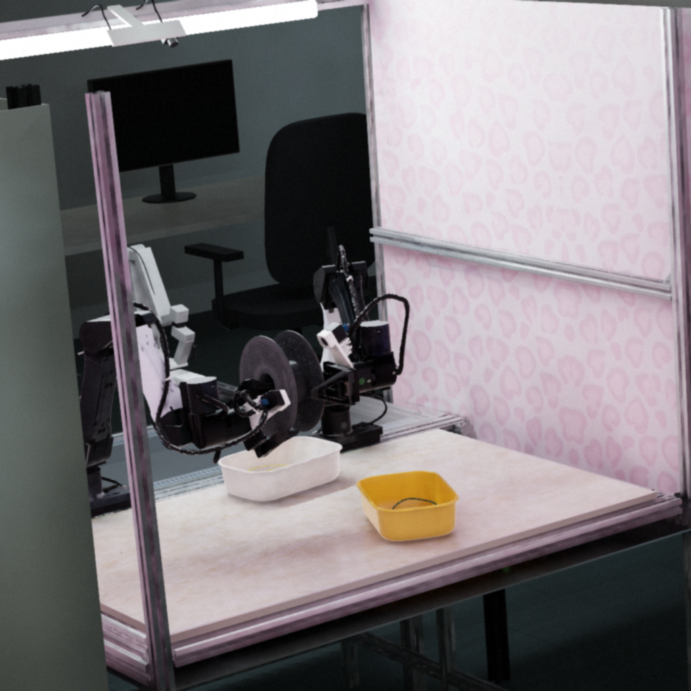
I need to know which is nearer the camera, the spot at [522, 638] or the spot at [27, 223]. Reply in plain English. Between the spot at [27, 223] and the spot at [522, 638], the nearer to the camera turns out to be the spot at [27, 223].
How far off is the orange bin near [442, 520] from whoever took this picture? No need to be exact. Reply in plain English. From where the picture was taken, the orange bin near [442, 520] is about 4.3 metres away.
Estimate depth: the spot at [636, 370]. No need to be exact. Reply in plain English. Looking through the camera, the spot at [636, 370] is about 4.7 metres away.
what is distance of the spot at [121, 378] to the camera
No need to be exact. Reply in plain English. The z-distance from the camera to the spot at [121, 378] is 3.8 metres.
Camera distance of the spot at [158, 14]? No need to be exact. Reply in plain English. The camera is separated from the spot at [158, 14] by 4.8 metres.
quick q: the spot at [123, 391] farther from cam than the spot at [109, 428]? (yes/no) No
